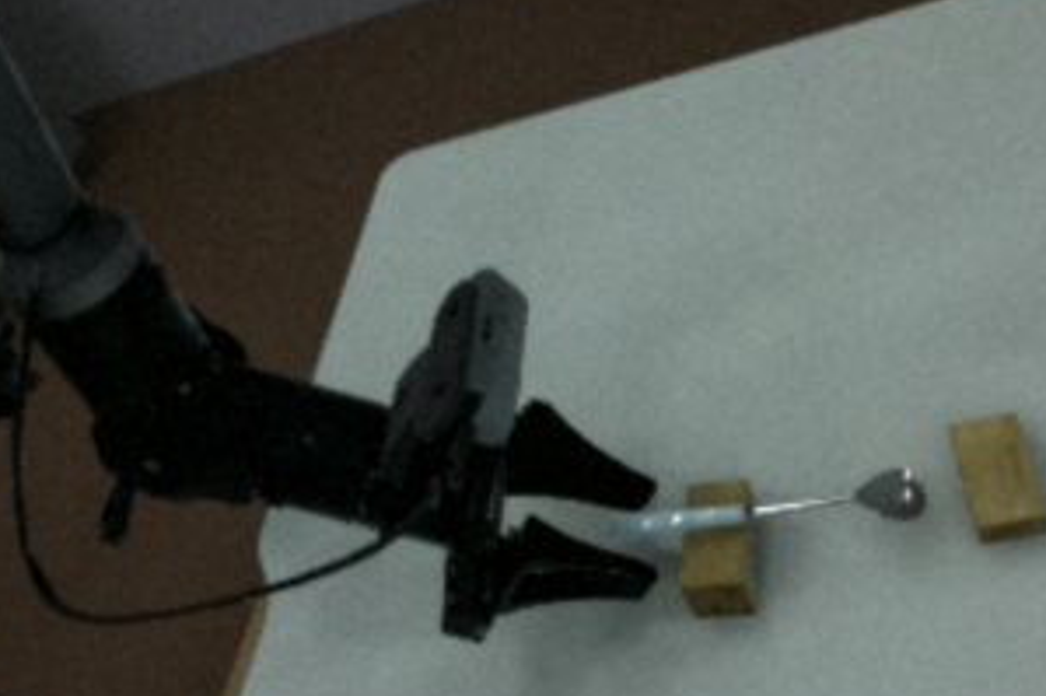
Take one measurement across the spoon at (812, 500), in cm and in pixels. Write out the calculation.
Real size ≈ 13.1 cm
Edges: (630, 515), (926, 492)
Apparent size = √((926 - 630)² + (515 - 492)²) = 297 px
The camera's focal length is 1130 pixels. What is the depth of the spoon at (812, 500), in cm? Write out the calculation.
Depth = focal length · real size / apparent size = 1130 · 13.1 / 297 = 49.8 cm
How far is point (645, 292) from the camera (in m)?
0.695
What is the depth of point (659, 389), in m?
0.637
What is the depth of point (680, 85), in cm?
82.3
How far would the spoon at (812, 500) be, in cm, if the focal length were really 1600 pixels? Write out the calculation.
Depth = focal length · real size / apparent size = 1600 · 13.1 / 297 = 70.6 cm
